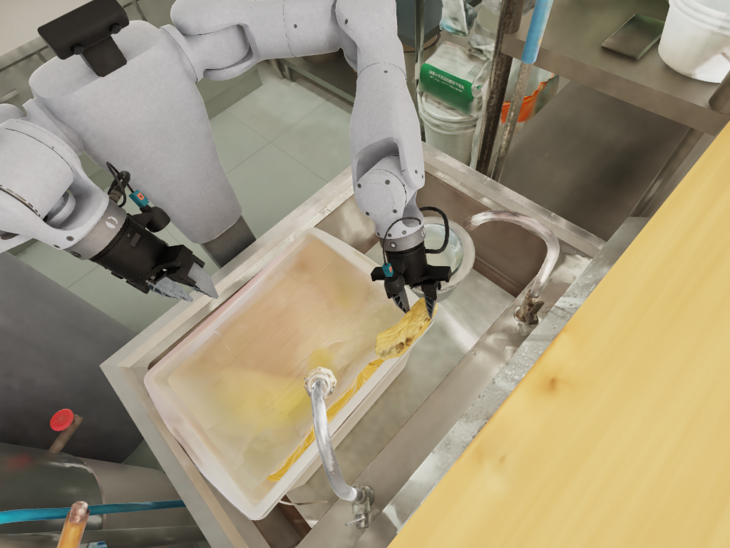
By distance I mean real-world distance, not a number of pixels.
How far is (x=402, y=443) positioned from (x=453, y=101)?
1.442m

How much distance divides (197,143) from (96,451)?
4.175ft

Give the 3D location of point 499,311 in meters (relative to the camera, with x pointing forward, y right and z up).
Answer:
(1.132, 0.383, -0.107)

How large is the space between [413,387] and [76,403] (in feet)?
3.536

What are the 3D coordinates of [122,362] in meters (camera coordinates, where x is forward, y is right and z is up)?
(0.899, -0.549, -0.201)

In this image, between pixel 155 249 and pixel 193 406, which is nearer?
pixel 155 249

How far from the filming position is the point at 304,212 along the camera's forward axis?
106.2cm

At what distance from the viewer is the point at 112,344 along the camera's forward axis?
1.434 m

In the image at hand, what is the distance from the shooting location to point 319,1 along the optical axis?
67.0 centimetres

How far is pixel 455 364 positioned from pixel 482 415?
42.2 centimetres

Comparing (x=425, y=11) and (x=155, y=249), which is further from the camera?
(x=425, y=11)

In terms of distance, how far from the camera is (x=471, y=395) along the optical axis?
789 mm

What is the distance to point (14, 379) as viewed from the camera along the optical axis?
3.509 feet

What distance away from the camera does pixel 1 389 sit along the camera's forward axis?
1.045m

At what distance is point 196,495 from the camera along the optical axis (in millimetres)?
738

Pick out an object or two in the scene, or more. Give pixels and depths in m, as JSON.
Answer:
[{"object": "dark rectangular slab", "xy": [633, 40], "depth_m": 0.796}, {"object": "pole", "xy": [525, 74], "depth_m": 0.842}]

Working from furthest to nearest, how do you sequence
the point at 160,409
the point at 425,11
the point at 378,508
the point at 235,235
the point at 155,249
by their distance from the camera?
the point at 425,11
the point at 235,235
the point at 160,409
the point at 378,508
the point at 155,249

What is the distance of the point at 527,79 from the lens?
0.853m
